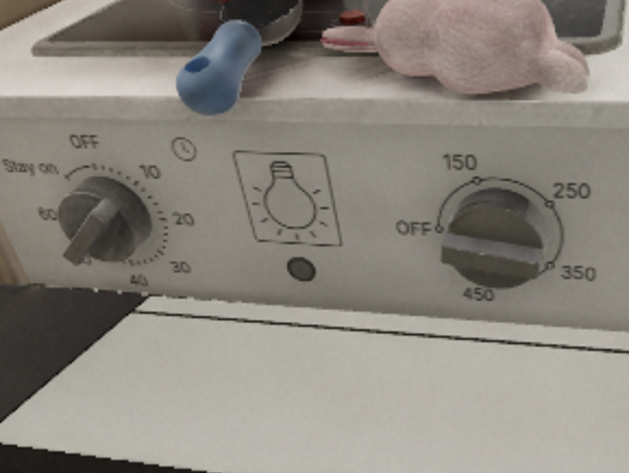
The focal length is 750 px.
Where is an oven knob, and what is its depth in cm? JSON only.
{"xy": [88, 214], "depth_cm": 33.2}
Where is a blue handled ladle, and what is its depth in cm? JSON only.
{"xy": [255, 11], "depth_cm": 32.9}
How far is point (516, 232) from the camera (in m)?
0.280
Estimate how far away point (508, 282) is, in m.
0.294
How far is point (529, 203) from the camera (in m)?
0.285
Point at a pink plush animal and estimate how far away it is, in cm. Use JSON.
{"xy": [488, 51], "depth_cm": 25.3}
